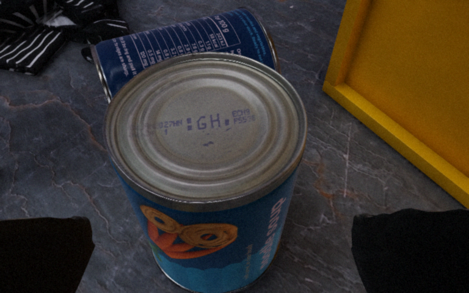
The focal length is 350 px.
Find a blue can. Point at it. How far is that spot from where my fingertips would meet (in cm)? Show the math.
Where the fingertips would meet: at (220, 215), depth ≈ 11.3 cm
Blue can: at (178, 128), depth ≈ 14.8 cm
Ahead = object depth − fingertip depth = 14.8 − 11.3 = 3.5 cm
Right of the fingertips ≈ -1.9 cm
Down from the fingertips ≈ -3.0 cm
Straight-line distance = √(ahead² + right² + down²) = √(3.5² + (-1.9)² + (-3.0)²) = 5.0 cm
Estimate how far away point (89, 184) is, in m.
0.256
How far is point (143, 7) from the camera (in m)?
0.400
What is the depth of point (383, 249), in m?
0.093
